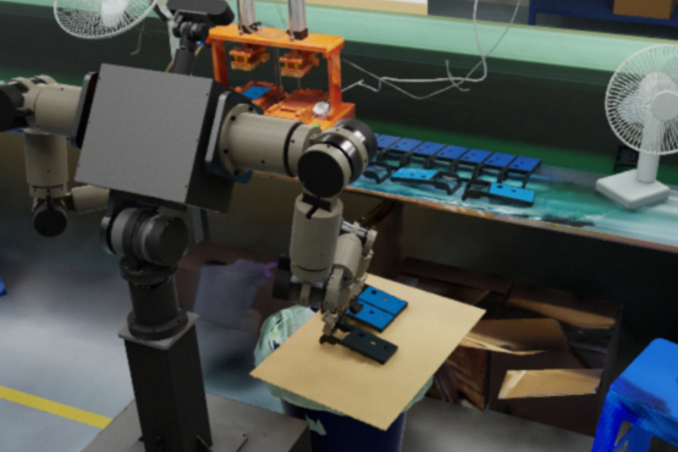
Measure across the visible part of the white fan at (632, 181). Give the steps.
Real size ≈ 17.0 cm
Endpoints: (598, 192), (657, 174)
Size in the image = √((657 - 598)² + (192 - 174)²) = 62 px
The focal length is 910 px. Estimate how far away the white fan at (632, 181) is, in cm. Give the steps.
Distance from the camera = focal length · real size / size in the image = 910 · 17.0 / 62 = 249.5 cm
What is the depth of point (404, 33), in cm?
398.2
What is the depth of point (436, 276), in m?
2.955
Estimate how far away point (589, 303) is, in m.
2.822
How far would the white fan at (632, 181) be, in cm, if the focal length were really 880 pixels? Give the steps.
Distance from the camera = focal length · real size / size in the image = 880 · 17.0 / 62 = 241.3 cm
